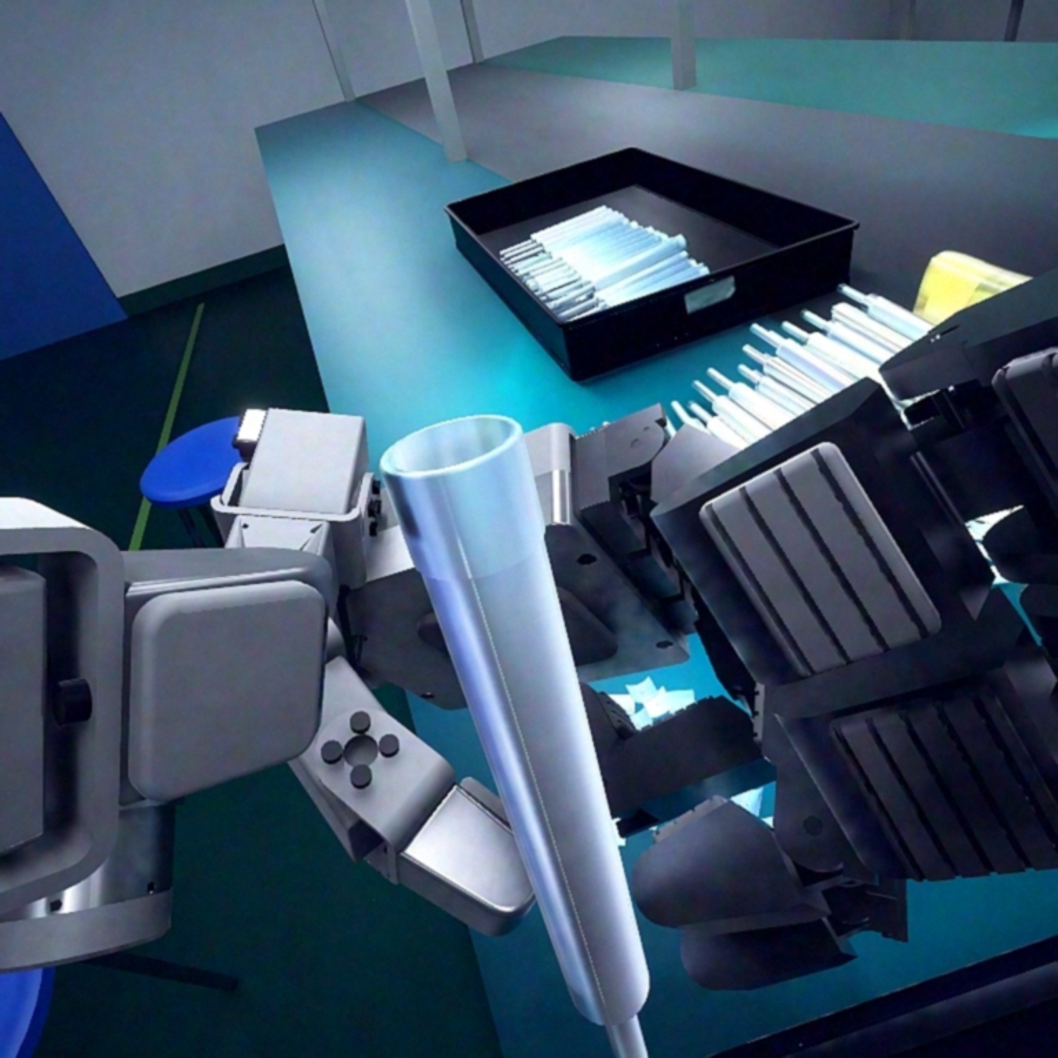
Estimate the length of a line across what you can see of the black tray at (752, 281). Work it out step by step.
Actual span ~ 34.6 cm
Edge pixels: (499, 297), (799, 201)
Span in pixels = sqrt((799 - 499)**2 + (297 - 201)**2) = 315 px
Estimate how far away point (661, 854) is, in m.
0.117
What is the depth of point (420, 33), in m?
1.357
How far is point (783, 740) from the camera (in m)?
0.115
